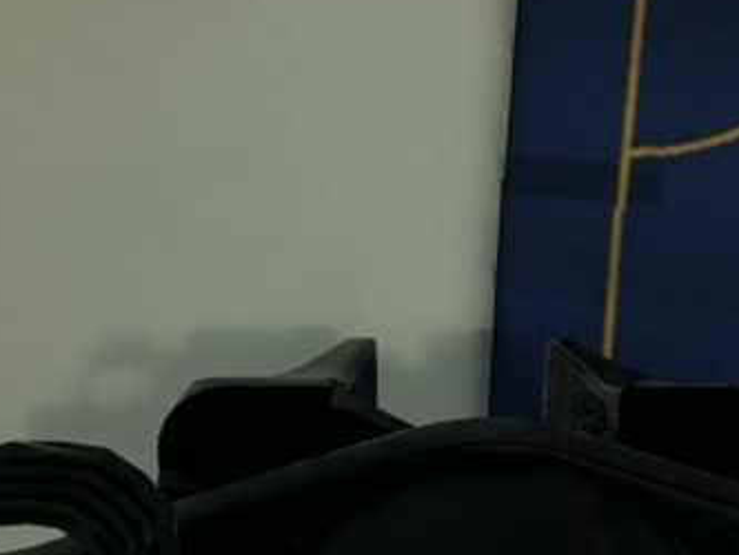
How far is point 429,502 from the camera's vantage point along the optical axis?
97 millimetres

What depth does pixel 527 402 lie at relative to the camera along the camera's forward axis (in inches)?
9.54

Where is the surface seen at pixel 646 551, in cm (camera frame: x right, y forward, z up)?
(2.8, 9.3, -2.8)

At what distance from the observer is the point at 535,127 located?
0.754 ft

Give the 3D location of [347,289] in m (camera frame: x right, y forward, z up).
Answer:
(-0.006, 0.258, -0.003)

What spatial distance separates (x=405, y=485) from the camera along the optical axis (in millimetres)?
103

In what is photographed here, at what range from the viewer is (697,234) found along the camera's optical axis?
0.717 ft

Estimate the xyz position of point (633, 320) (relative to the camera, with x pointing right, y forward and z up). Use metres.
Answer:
(0.066, 0.228, -0.011)

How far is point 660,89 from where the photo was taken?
217mm

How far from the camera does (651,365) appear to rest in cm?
22.8

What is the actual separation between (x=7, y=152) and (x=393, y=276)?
124 millimetres

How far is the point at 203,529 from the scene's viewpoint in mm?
109

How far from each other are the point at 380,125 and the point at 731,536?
0.16 meters

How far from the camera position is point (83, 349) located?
28.8 cm

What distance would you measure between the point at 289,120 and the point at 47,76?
7.6 cm
